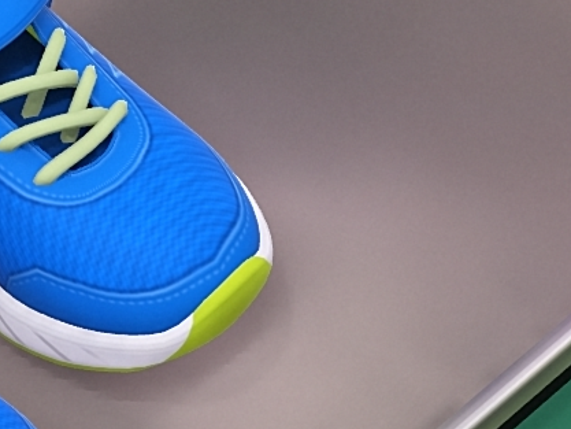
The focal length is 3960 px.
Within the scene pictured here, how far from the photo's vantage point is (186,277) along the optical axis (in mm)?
1010

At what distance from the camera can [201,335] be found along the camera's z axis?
1.016 metres

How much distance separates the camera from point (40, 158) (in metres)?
1.019

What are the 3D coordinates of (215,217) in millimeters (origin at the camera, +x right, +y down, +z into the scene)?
(-18, 1, 1019)

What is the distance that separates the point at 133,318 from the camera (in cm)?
101.2

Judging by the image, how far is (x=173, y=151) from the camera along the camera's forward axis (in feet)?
3.380

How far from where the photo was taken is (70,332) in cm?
102.2

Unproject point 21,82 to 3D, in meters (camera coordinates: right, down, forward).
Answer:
(-0.068, -0.034, 1.017)

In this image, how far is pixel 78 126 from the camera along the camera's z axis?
1.022 meters

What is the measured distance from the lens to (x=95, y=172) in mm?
1021

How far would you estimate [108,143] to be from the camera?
103.0 cm
